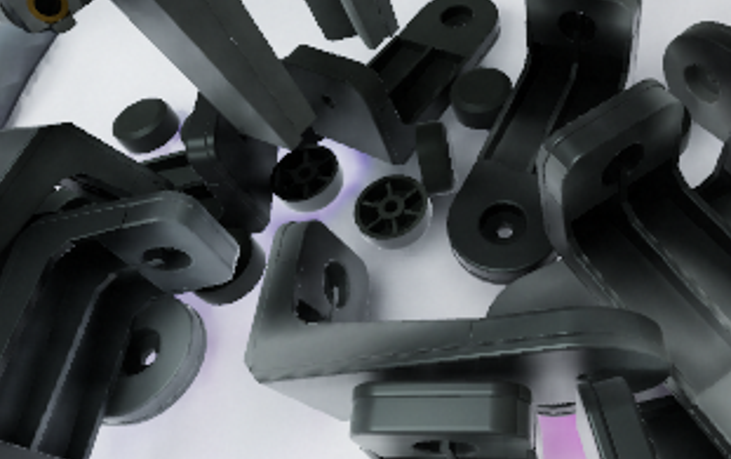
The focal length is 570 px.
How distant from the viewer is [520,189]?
0.16 m

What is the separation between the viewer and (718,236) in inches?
4.94

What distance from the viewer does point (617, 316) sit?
0.10 meters

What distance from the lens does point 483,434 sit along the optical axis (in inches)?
3.97

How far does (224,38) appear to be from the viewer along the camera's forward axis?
0.429ft

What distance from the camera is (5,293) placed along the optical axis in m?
0.15

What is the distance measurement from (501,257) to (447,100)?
0.224 ft

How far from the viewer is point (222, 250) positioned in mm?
165

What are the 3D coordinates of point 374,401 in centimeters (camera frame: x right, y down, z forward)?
(0.3, 3.1, 11.0)

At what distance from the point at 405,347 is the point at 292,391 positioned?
0.102 feet

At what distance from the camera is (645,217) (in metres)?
0.14

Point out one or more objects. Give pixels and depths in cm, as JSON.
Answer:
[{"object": "black bracket", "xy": [8, 401], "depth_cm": 14.7}]

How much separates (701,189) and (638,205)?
0.061 ft

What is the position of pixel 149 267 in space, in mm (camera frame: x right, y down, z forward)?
(-55, 8, 166)
